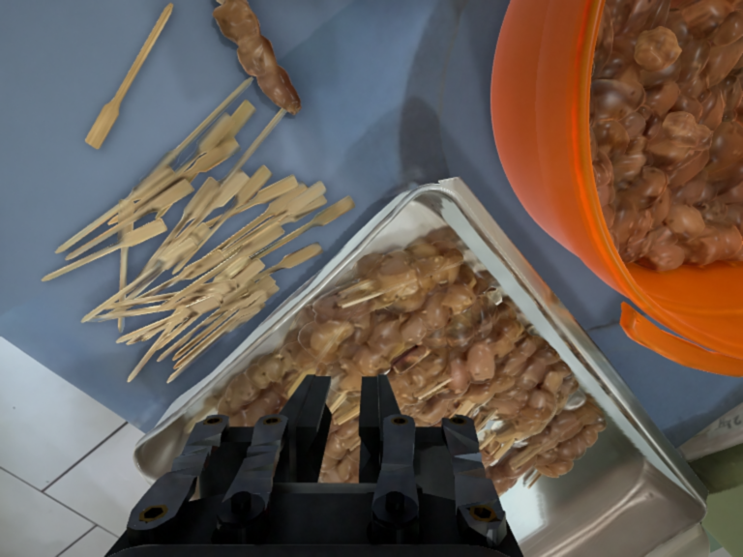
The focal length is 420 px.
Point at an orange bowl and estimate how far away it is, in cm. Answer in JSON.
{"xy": [704, 313], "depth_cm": 26.0}
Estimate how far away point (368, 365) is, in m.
0.324
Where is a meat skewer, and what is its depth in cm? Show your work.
Position in the image: (260, 56)
Opposite edges: (241, 65), (272, 47)
Apparent span = √((272 − 241)² + (65 − 47)²) = 36 px
Physical span ≈ 2.2 cm
Distance from the camera = focal length × physical span ÷ apparent span = 420 × 2.2 ÷ 36 = 25.7 cm
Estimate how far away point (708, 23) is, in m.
0.246
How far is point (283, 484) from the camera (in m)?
0.113
